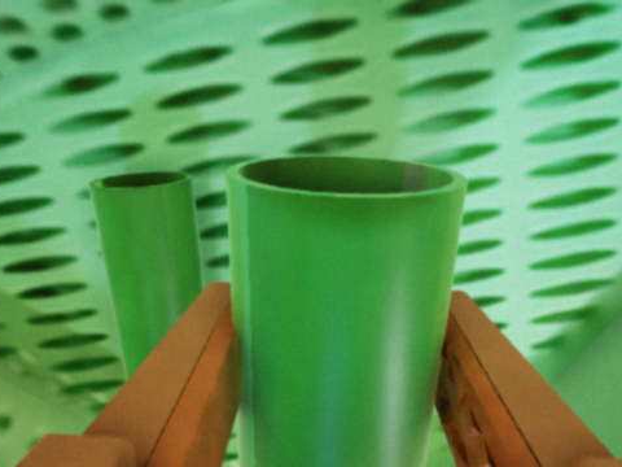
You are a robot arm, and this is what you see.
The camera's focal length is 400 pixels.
depth offset the surface at (600, 17) relative to the green tube at (351, 278): 0.08 m
the surface at (456, 279) range from camera: 0.15 m
estimated depth of the surface at (595, 324): 0.15 m
